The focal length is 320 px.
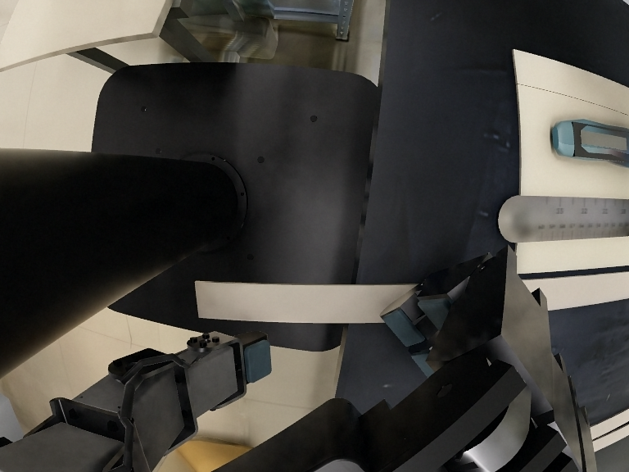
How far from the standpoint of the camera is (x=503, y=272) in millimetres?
82

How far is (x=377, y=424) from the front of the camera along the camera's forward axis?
0.06 meters

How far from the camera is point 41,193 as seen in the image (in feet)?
0.48

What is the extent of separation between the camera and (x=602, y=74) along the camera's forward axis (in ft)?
0.51

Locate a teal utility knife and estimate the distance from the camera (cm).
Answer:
(611, 138), 14.7 cm

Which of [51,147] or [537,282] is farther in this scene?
[51,147]

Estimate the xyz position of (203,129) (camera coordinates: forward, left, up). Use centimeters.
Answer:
(57.7, 21.5, 20.7)

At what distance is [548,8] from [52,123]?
5.025ft

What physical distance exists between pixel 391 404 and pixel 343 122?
0.49 meters

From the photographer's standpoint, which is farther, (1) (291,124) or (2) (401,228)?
(1) (291,124)

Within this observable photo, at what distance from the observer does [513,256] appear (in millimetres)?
94

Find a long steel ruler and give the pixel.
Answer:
[547,212]

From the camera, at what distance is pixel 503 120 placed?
16.6 cm

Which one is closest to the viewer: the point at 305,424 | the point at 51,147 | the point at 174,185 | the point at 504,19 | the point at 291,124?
the point at 305,424

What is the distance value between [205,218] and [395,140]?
12.60 inches

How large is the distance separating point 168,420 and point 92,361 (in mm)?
1496

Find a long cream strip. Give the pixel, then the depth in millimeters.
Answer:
(601, 442), 209 millimeters

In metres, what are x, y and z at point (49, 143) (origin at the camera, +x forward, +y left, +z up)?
(0.984, 1.100, 0.382)

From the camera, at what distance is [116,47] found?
3.002 ft

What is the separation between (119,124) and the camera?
577mm
